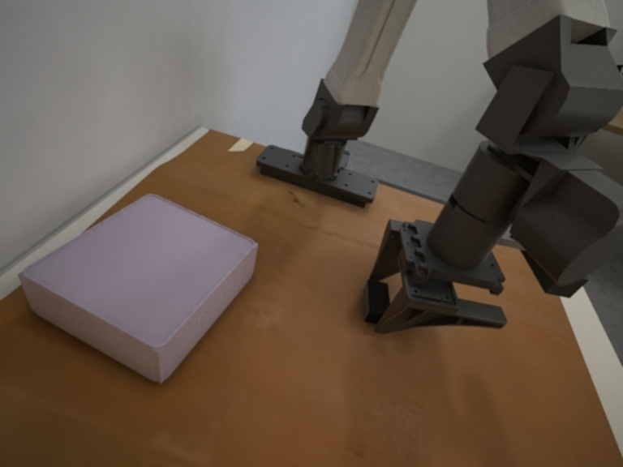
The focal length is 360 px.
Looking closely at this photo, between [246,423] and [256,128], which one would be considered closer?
[246,423]

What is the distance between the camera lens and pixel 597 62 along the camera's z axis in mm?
242

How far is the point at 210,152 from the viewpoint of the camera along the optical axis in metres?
0.613

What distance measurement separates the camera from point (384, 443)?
1.017ft

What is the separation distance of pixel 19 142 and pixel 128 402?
253 mm

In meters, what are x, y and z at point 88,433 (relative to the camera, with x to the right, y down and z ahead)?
(-0.165, 0.147, 0.268)

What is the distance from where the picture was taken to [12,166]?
1.094 ft

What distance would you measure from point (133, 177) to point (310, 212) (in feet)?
0.857

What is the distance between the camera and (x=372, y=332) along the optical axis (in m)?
0.399

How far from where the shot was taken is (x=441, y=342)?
40.9 centimetres

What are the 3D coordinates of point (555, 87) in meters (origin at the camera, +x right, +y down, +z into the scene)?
(0.155, -0.092, 0.231)

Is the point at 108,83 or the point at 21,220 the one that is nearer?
the point at 21,220

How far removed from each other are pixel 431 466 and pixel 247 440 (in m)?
0.155

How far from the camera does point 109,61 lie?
40.8cm

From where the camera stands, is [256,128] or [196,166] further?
[256,128]

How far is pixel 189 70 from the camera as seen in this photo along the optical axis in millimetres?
582

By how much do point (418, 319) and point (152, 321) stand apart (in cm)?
24.5
